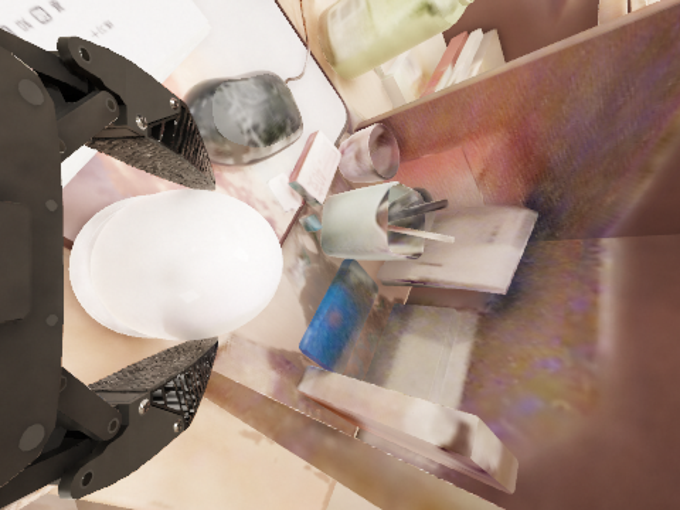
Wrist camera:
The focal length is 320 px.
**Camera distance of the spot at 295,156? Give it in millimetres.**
About 329 millimetres.

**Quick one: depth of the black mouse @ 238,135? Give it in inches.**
I'd estimate 9.7 inches.

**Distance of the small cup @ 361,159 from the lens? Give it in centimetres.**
Maybe 34.4 centimetres.

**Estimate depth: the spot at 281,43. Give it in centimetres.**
About 32.0 centimetres from the camera.

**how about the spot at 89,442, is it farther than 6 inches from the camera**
no

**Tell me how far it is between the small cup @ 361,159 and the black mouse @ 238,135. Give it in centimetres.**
It's about 14.2 centimetres.

